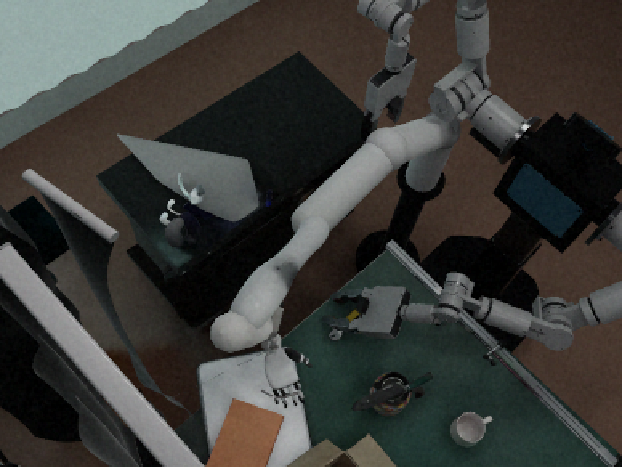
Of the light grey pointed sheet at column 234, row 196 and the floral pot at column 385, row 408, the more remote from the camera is the light grey pointed sheet.
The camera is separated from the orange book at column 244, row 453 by 1.95 m.
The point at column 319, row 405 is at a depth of 2.07 m.
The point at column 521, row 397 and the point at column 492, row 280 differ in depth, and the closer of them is the point at column 521, row 397.
